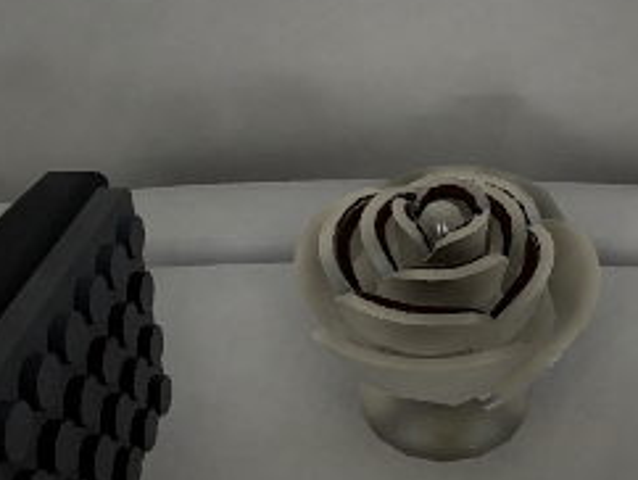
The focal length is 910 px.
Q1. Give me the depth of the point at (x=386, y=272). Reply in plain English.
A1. It's roughly 2.8 inches from the lens.

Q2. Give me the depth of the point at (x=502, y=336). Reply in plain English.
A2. It's roughly 2.7 inches from the lens.

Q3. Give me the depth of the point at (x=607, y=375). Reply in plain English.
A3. It's roughly 3.3 inches from the lens.

